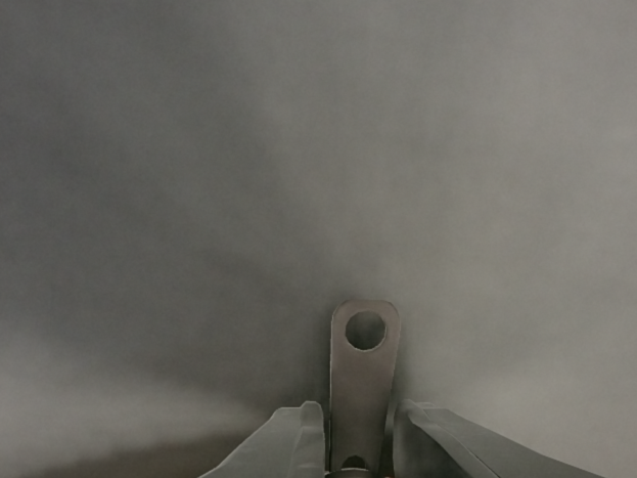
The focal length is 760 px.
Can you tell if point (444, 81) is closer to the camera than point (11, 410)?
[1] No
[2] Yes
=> 2
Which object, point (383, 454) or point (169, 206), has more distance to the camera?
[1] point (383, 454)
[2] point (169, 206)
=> 1
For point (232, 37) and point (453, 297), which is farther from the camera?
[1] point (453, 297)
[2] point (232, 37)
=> 1
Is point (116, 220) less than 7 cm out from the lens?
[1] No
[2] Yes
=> 1
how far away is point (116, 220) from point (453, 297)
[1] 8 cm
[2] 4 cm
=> 2
